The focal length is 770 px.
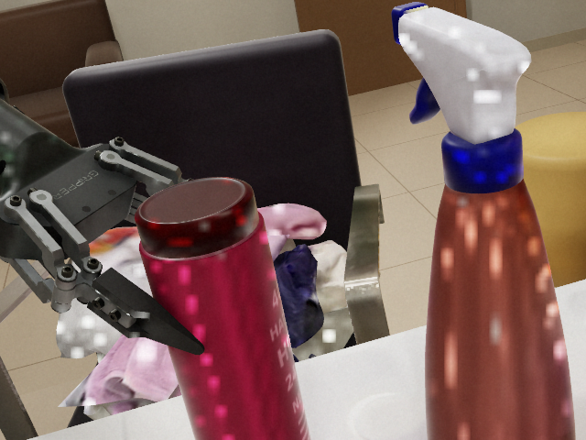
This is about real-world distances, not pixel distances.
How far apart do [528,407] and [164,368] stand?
754mm

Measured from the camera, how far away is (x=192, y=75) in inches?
52.82

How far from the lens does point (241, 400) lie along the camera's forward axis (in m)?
0.383

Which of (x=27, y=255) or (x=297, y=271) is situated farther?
(x=297, y=271)

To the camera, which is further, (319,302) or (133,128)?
(133,128)

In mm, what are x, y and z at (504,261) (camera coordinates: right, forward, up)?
(81, 296, -16)

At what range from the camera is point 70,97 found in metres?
1.372

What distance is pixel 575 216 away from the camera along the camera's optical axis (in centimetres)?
209.4

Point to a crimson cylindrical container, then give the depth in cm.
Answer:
[219, 294], 35.8 cm

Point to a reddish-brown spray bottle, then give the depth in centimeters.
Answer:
(521, 379), 31.0 centimeters

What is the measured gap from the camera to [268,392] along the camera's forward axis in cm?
38.8

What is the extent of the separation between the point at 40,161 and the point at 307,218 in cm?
91.6

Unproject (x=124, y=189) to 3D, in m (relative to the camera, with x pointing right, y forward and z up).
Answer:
(-0.091, 0.416, 0.016)

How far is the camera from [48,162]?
1.342 ft

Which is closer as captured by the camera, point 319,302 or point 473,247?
point 473,247

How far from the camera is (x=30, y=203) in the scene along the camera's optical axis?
38.0cm

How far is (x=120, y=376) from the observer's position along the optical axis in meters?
1.022

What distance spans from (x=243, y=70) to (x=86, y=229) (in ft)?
3.184

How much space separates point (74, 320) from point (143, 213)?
2.769 ft
